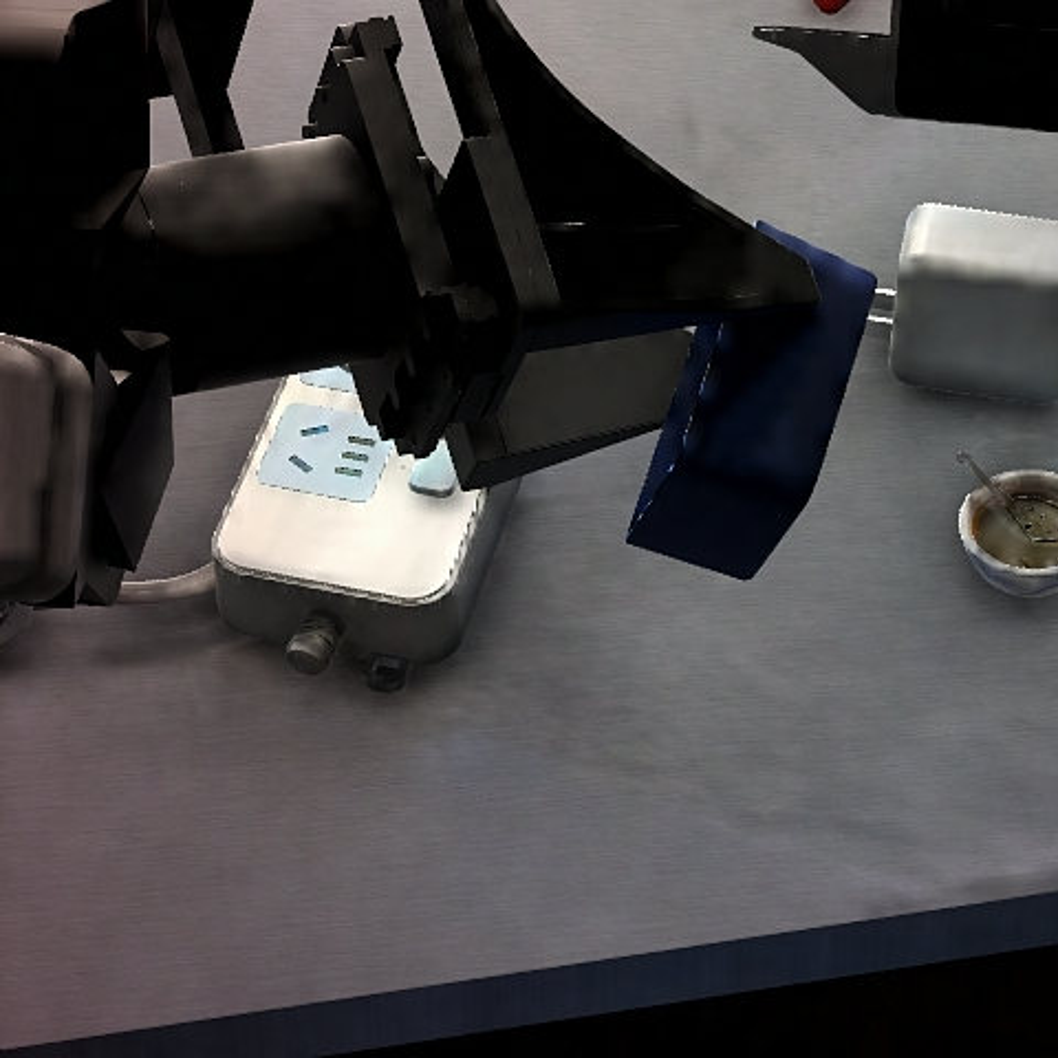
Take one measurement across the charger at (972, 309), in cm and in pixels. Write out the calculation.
True size ~ 5.8 cm
Opposite edges: (961, 392), (986, 211)
Size in pixels = sqrt((986 - 961)**2 + (392 - 211)**2) = 183 px
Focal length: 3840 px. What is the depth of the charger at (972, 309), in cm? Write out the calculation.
Depth = focal length * true size / size in pixels = 3840 * 5.8 / 183 = 121.7 cm
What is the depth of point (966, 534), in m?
1.116
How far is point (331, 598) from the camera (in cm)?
107.4
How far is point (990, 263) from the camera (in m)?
1.145
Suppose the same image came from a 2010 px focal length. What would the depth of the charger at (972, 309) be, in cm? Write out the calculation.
Depth = focal length * true size / size in pixels = 2010 * 5.8 / 183 = 63.7 cm
